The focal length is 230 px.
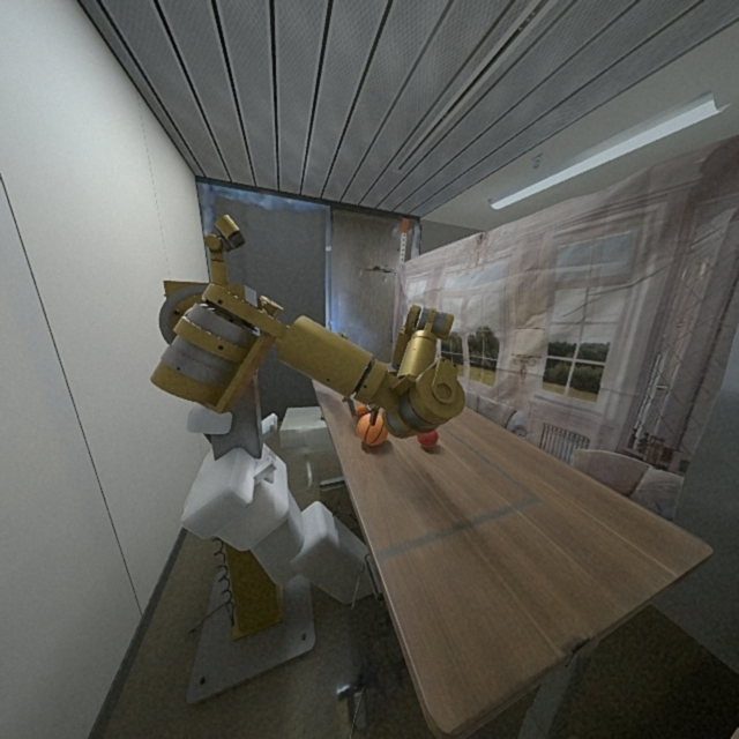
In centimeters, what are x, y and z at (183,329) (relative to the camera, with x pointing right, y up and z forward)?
(-25.0, 5.3, 31.1)

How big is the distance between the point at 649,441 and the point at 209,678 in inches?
65.05

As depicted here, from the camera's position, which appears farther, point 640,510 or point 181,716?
point 181,716

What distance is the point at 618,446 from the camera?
0.687 meters

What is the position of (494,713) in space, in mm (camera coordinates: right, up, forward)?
(164, -451, 305)

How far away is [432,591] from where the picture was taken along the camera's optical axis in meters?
0.424

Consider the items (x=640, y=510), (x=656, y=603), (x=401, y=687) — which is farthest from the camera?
(x=656, y=603)

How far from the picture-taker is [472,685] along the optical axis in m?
0.320

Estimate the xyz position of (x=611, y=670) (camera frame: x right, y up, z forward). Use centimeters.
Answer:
(96.3, -119.8, 92.6)

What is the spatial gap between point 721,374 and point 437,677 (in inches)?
33.25

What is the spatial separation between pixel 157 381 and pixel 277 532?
0.826 m

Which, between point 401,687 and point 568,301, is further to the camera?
point 401,687

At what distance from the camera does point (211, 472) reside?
71.5cm

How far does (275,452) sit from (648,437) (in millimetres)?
2375

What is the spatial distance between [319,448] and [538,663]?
212.3 centimetres

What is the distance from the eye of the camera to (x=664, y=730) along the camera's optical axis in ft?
2.609

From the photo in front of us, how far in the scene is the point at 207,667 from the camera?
87.9 centimetres

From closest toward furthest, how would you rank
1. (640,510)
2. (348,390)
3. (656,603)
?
(348,390)
(640,510)
(656,603)

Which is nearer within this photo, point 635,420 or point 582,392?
point 635,420

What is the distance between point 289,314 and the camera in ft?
8.280

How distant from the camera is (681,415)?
573mm

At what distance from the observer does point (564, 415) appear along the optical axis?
82.8 cm

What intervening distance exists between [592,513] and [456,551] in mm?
408
